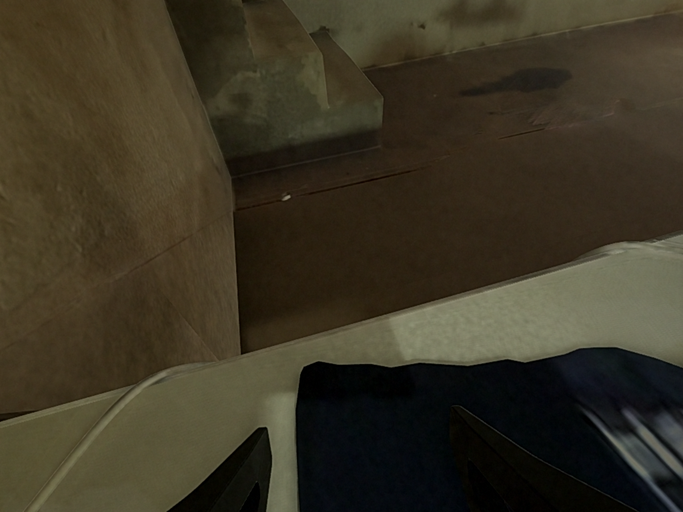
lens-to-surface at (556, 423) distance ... 134 mm
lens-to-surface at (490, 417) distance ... 137 mm
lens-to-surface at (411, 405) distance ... 142 mm
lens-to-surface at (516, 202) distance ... 1411 mm
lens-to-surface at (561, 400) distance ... 140 mm
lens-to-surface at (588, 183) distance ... 1469 mm
